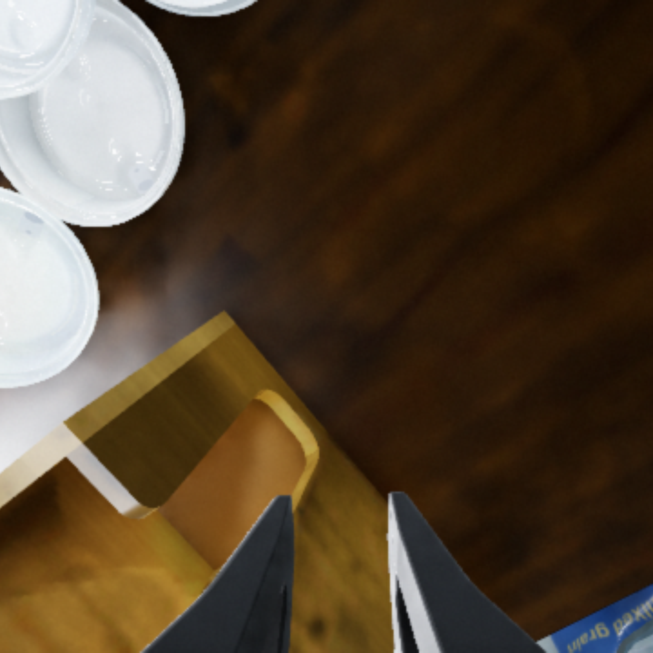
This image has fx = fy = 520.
Along its own axes, the gripper should go toward the spot at <147, 109> by 80 mm to the left and 67 mm up.
The spot at <87, 510> lies to the gripper's left.
The lateral correction needed for the spot at <316, 452> is to the left.
Along where the gripper points, the separation between its tips and the spot at <147, 109> is 164 mm.
The fingertips would draw level with the spot at <316, 452> after a forward move of 117 mm.
